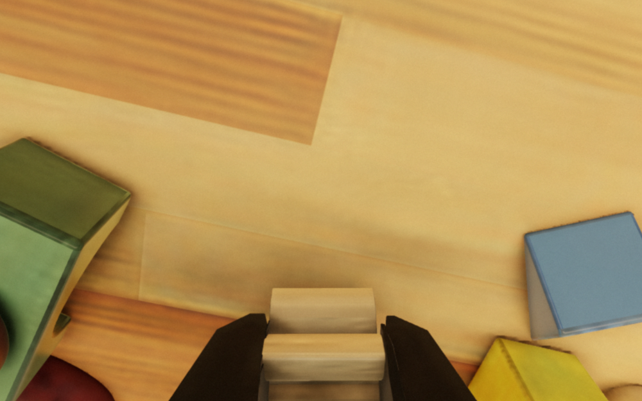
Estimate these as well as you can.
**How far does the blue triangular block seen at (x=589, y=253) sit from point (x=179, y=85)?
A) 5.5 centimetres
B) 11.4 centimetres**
B

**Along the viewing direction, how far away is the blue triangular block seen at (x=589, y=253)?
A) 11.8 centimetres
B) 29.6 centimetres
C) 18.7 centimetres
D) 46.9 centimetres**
A

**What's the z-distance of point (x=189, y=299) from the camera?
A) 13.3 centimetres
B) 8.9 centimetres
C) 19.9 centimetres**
A

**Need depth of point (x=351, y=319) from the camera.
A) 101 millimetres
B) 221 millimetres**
A

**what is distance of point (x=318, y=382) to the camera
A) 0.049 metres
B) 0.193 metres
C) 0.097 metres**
C

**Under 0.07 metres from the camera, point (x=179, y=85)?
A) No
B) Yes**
A

